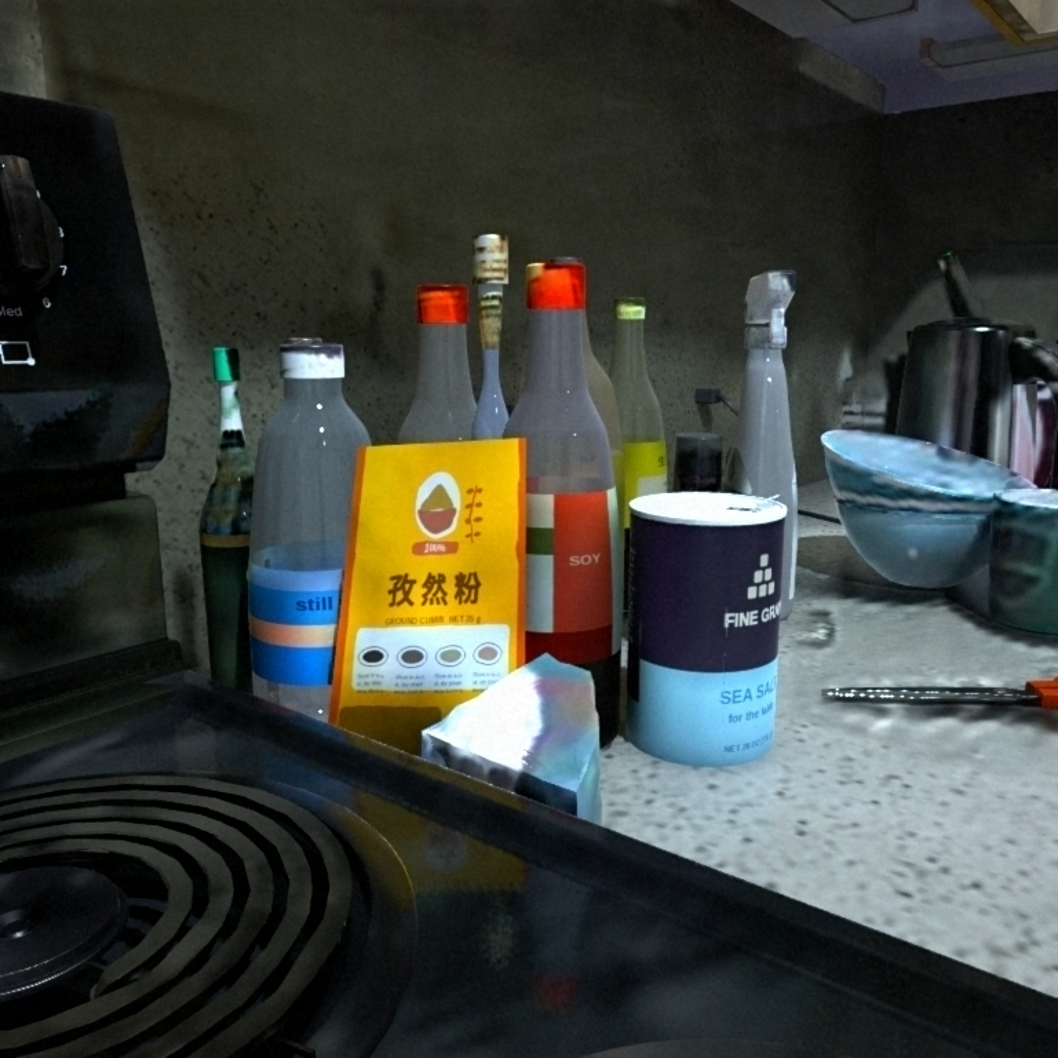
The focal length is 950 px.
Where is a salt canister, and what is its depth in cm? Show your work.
Pixel: (674, 699)
Opposite edges: (704, 767), (707, 491)
Apparent size = √((707 − 704)² + (767 − 491)²) = 276 px
Real size ≈ 15.5 cm
Distance = focal length × real size ÷ apparent size = 950 × 15.5 ÷ 276 = 53.4 cm
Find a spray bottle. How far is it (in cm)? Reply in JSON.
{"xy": [770, 459], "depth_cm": 74.6}
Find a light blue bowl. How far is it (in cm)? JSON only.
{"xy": [914, 474], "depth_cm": 96.8}
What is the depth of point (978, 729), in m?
0.56
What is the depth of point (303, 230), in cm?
69.7
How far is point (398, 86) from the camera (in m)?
0.75
